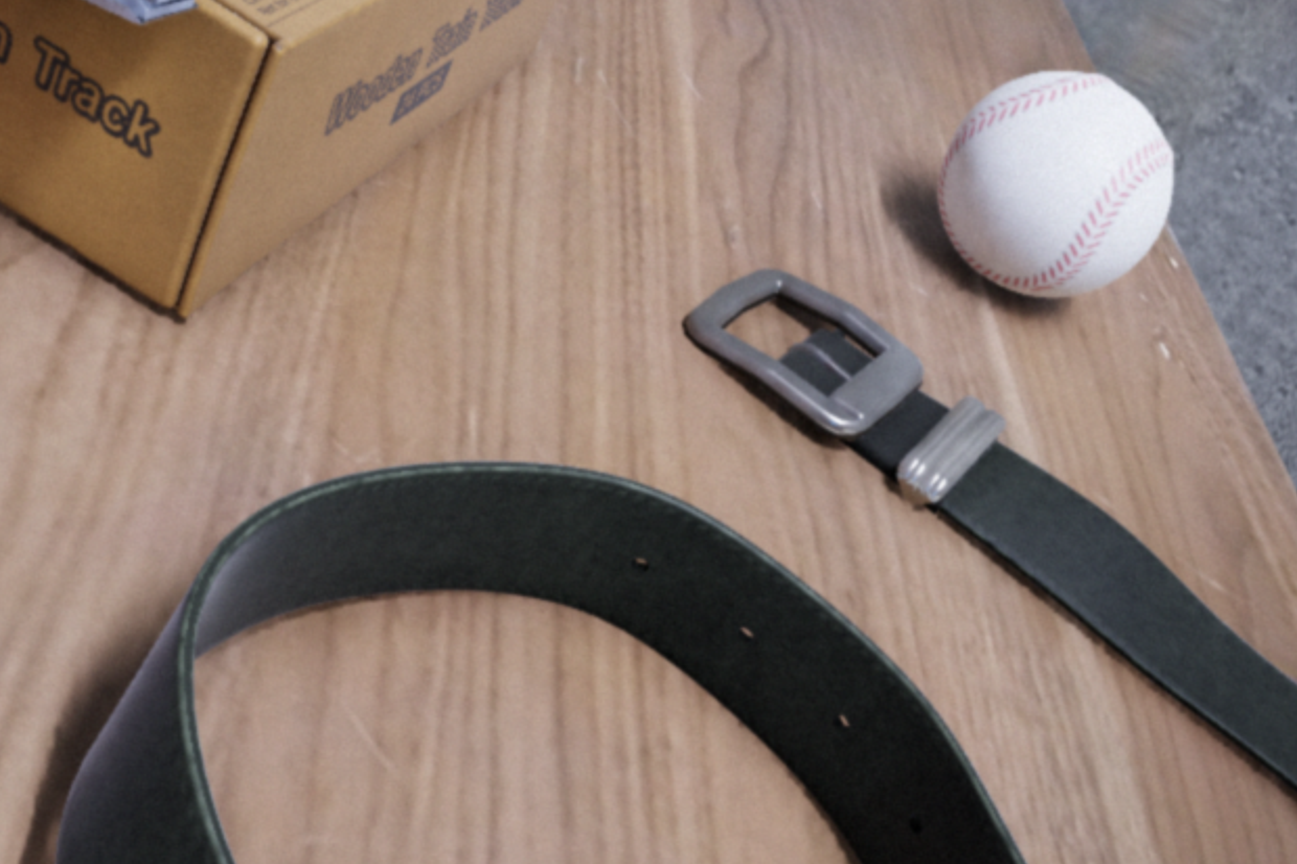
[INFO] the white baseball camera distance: 496 mm
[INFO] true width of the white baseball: 69 mm
